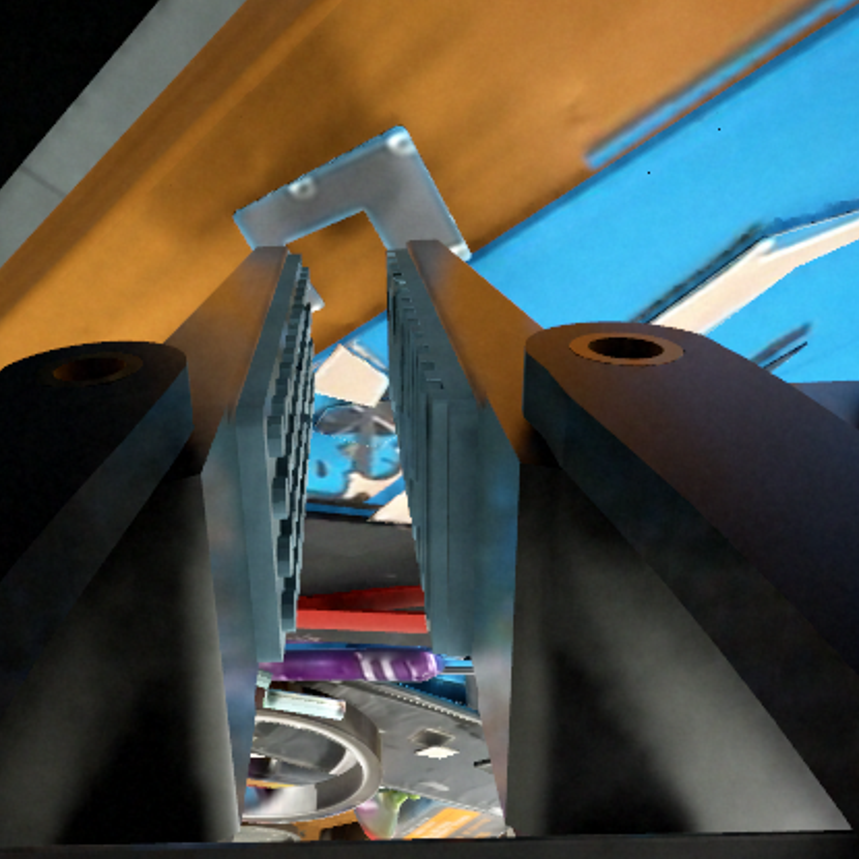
Approach-axis distance from fingertips to the small metal bracket, please. [centimetres] Answer: ~0.8 cm
Sighting down the gripper, is the flat beige scrap near x=742, y=268 within 4.1 cm of that line? Write 1 for yes and 0 for no. Answer: 0
which way in the cam pic up or down so the jaws face the small metal bracket Answer: up
How far forward until the jaws are level with the flat beige scrap near x=742, y=268? [centimetres] Answer: ~1.2 cm
From the tips of the fingers, how far forward along the approach axis is the purple screwdriver? [centimetres] Answer: ~7.9 cm
